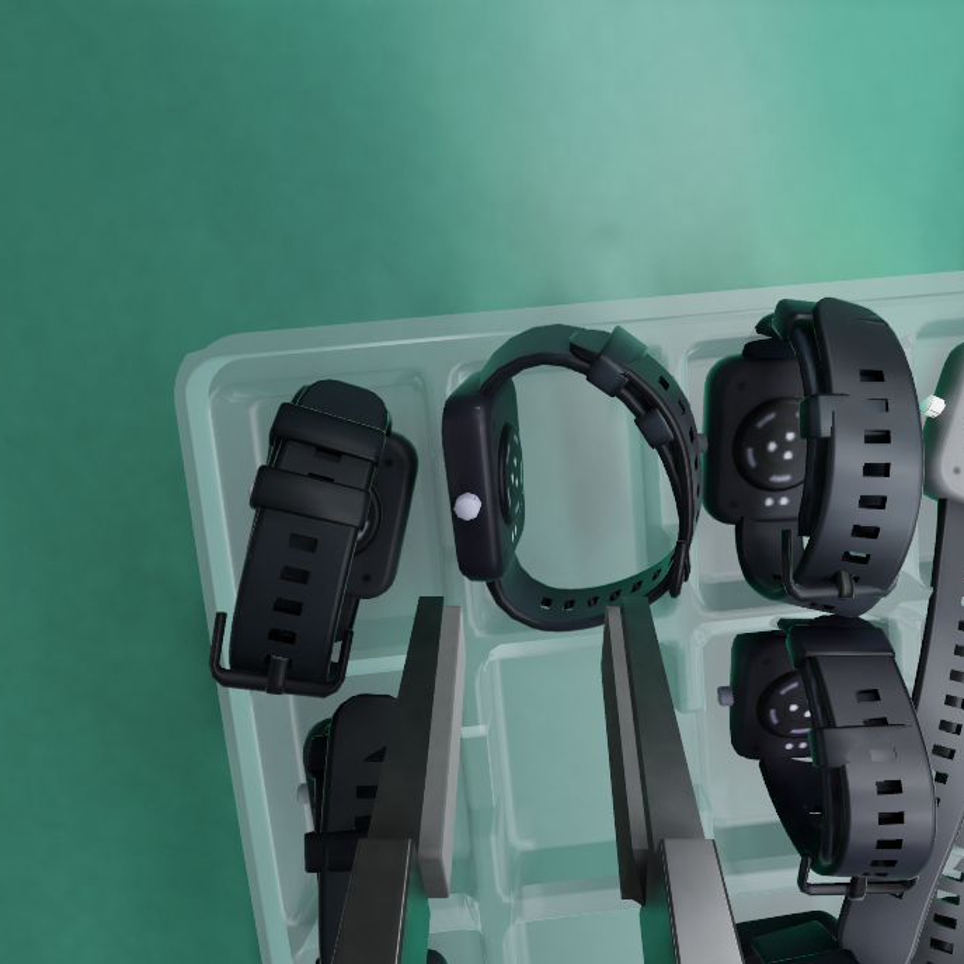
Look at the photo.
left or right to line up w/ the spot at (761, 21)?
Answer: right
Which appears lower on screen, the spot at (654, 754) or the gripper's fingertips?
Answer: the spot at (654, 754)
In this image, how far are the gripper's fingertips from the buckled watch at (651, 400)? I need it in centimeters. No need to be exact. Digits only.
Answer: 6
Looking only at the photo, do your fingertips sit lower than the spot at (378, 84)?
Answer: yes
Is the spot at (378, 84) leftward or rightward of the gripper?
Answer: left
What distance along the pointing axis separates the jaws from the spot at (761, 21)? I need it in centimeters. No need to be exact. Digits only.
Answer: 15
